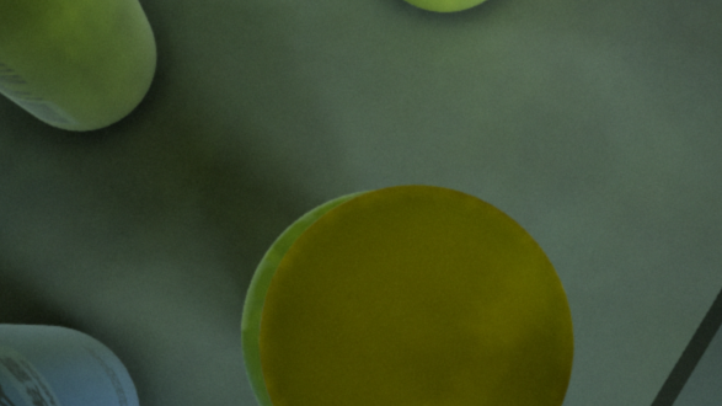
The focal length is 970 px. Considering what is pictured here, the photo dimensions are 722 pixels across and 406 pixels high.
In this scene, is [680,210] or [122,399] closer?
[122,399]

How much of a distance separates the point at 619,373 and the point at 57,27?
0.203 m

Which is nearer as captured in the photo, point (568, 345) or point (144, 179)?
point (568, 345)

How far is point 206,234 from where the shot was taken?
1.024ft

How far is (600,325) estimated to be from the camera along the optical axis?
0.316 metres

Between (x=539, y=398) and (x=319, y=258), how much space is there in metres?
0.033

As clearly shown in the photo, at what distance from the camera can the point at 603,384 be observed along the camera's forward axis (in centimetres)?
31.4

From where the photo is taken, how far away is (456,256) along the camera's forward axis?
0.407 feet

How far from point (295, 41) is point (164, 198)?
0.067 meters

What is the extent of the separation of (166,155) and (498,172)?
108 millimetres

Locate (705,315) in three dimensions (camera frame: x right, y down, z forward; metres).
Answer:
(0.110, 0.036, 0.318)

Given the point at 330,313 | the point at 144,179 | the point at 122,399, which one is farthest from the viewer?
the point at 144,179

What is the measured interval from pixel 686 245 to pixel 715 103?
0.047 m

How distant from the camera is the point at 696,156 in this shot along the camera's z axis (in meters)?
0.324

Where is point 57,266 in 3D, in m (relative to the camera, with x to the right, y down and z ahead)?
(-0.098, 0.020, 0.308)

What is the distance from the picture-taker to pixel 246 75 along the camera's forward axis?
319 mm

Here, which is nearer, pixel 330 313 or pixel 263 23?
pixel 330 313

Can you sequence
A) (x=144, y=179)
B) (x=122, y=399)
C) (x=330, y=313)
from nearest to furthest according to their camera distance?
(x=330, y=313) → (x=122, y=399) → (x=144, y=179)

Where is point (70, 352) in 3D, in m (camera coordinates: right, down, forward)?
(-0.075, 0.038, 0.245)

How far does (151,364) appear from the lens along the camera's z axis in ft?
1.005

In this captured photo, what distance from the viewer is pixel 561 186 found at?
1.052ft

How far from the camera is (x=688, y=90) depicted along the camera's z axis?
0.327 m
